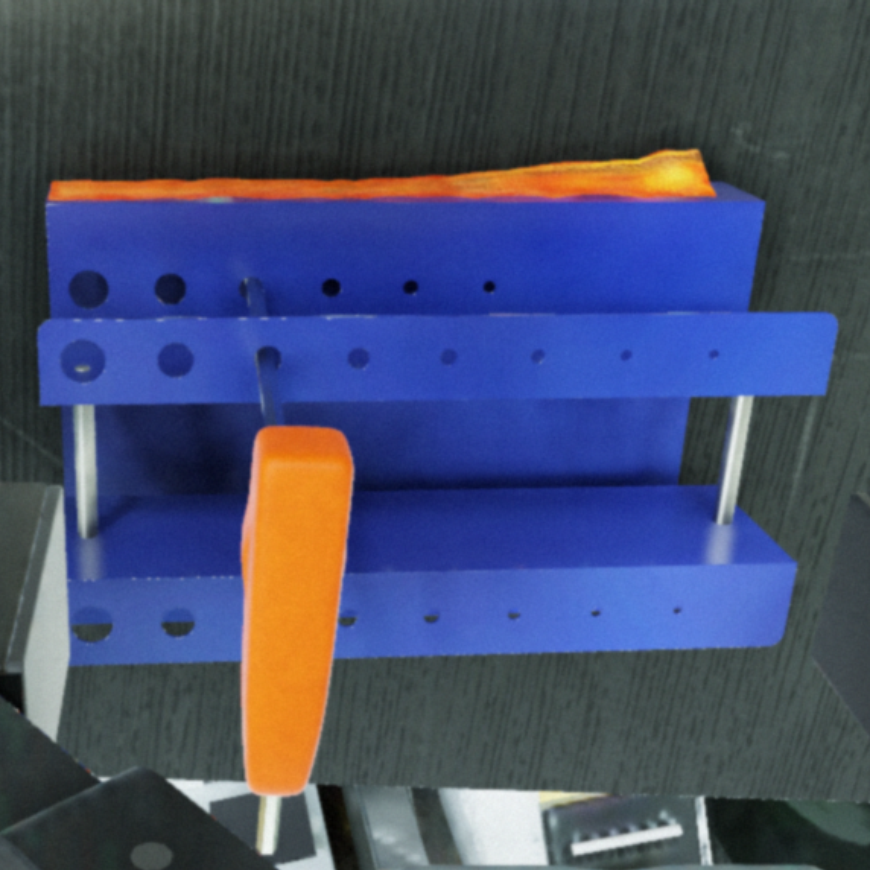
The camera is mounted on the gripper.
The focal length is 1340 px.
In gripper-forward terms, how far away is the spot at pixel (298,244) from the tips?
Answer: about 20.2 cm
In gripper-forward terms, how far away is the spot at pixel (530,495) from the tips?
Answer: about 20.0 cm
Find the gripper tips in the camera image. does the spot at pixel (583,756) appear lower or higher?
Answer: lower
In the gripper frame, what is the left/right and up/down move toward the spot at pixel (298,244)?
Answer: 0.1 cm left, 1.4 cm down
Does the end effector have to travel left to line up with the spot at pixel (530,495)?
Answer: no
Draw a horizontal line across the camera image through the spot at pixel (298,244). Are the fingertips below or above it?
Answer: below
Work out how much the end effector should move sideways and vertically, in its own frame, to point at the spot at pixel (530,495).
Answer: 6.6 cm right, 8.6 cm down
